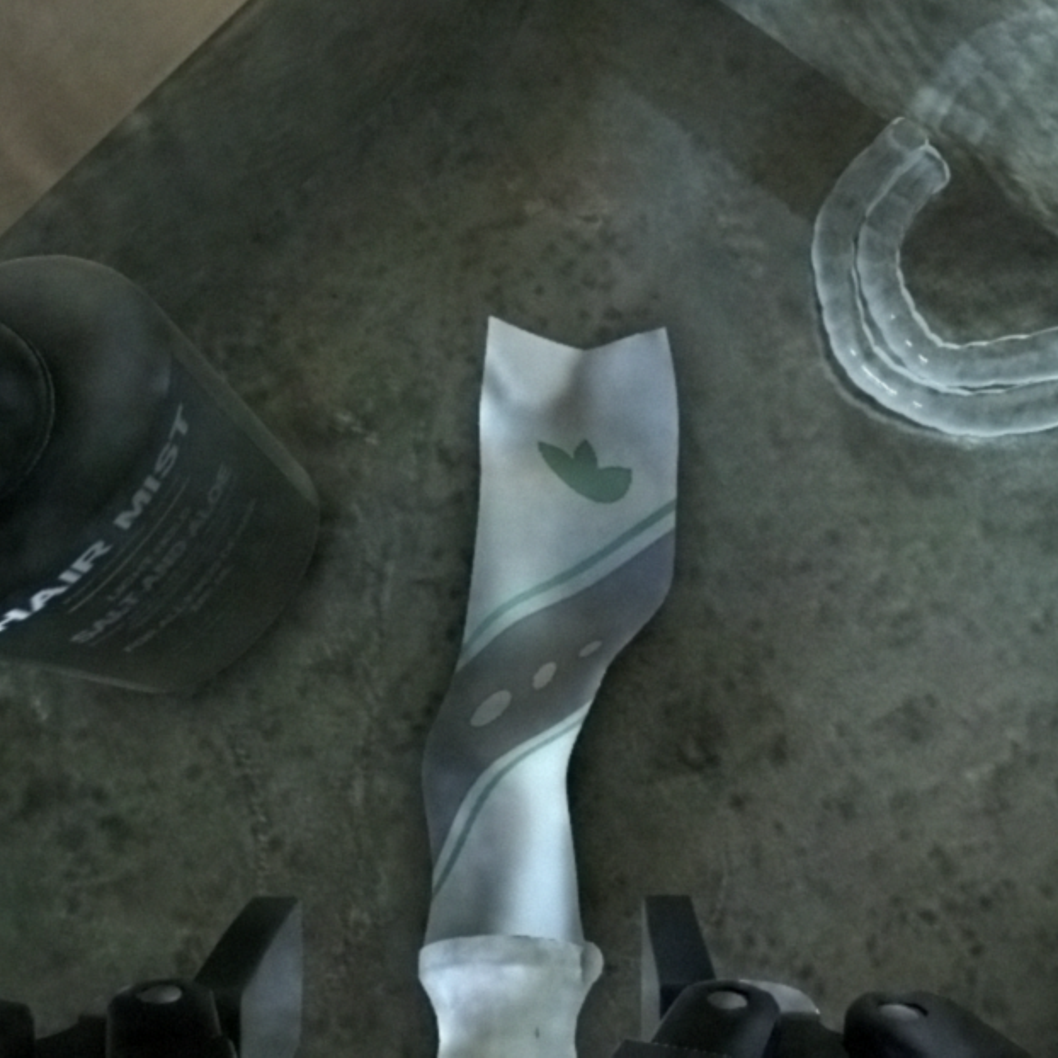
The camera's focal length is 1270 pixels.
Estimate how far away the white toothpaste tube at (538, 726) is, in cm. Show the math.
Physical size ≈ 12.7 cm
Endpoints: (507, 935), (595, 347)
Size in pixels = √((595 - 507)² + (935 - 347)²) = 595 px
Distance from the camera = focal length · physical size / size in pixels = 1270 · 12.7 / 595 = 27.1 cm
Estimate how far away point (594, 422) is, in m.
0.287
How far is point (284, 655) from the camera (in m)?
0.281
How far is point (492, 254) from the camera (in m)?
0.307
